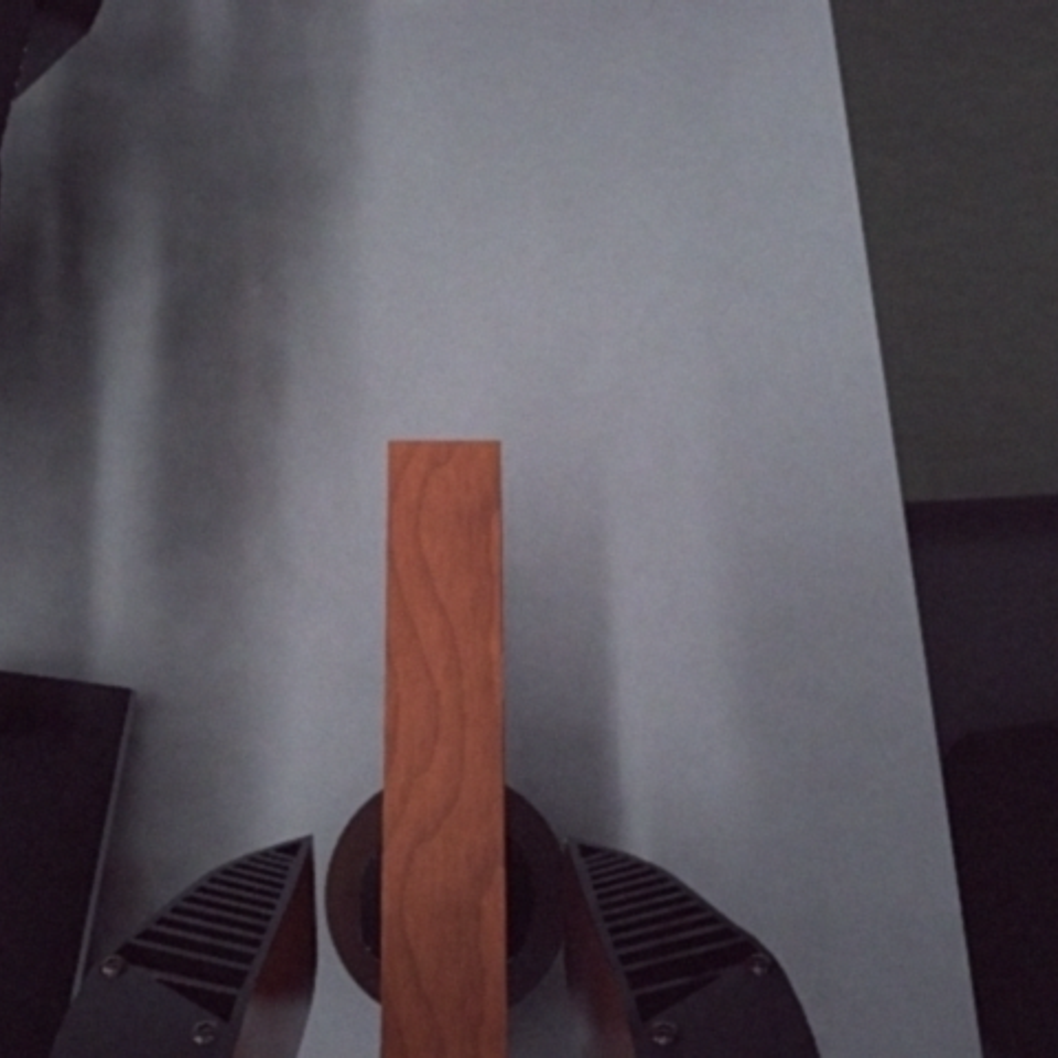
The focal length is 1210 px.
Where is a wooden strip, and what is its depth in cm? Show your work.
Position in the image: (428, 651)
Edges: (384, 749), (504, 749)
Apparent size = 504 - 384 = 120 px
Physical size ≈ 2.0 cm
Distance = focal length * physical size / apparent size = 1210 * 2.0 / 120 = 20.2 cm
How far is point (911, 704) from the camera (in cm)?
29.5
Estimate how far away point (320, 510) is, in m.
0.307
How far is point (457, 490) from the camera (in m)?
0.212
